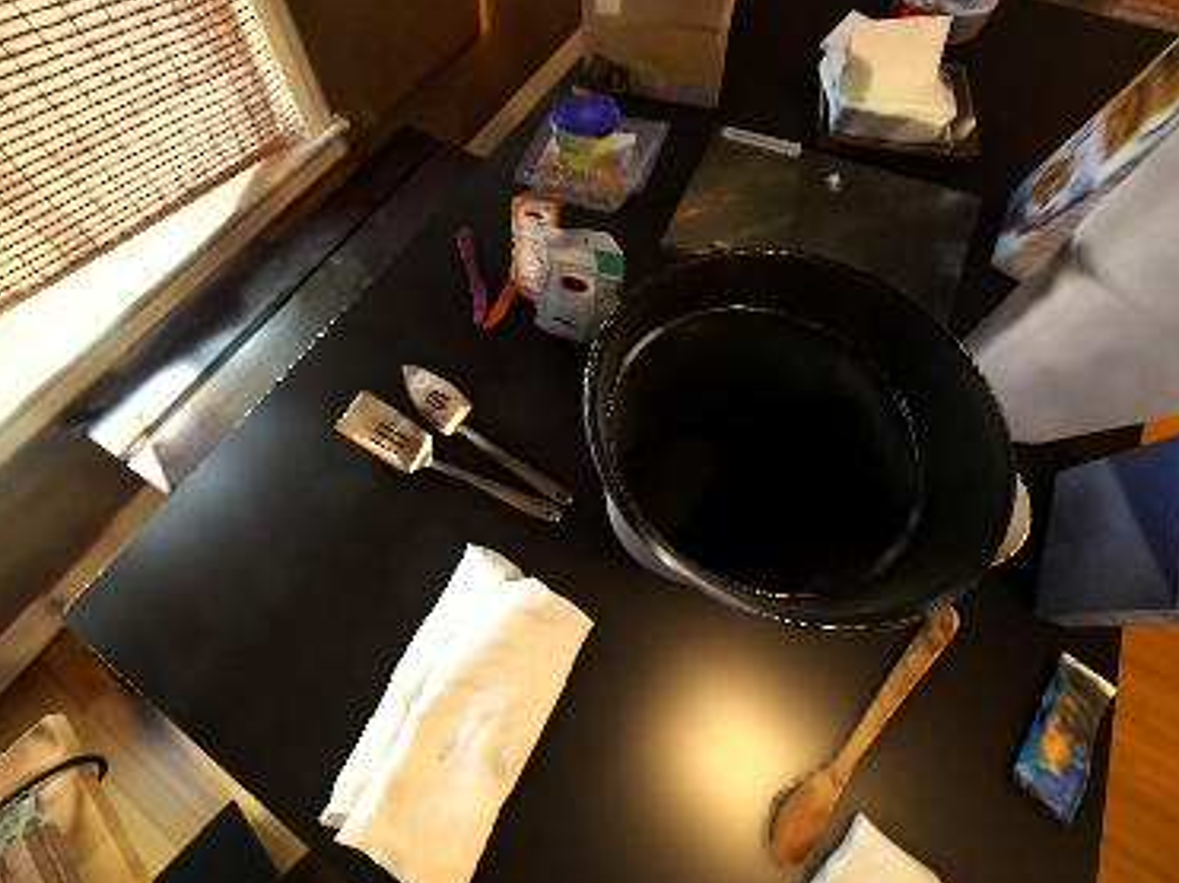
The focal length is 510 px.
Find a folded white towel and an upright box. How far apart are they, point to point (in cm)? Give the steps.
Folded white towel: pixel (398, 786), depth ≈ 42.5 cm
Upright box: pixel (1126, 563), depth ≈ 46.1 cm
Offset in the image plane ≈ 67.5 cm
Depth offset = 46.1 − 42.5 = 3.6 cm
Total distance = √(offset in the image plane² + depth offset²) = √(67.5² + 3.6²) = 67.6 cm
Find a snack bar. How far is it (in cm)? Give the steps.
Pixel: (1072, 694)
Edges: (1039, 803), (1092, 673)
Apparent span = √((1092 − 1039)² + (803 − 673)²) = 140 px
Actual span ≈ 13.3 cm
Distance = focal length × actual span / apparent span = 510 × 13.3 / 140 = 48.5 cm
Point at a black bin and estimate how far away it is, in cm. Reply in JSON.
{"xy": [853, 484], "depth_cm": 44.0}
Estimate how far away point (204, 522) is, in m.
0.586
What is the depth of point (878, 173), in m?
0.775
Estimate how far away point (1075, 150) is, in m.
0.665
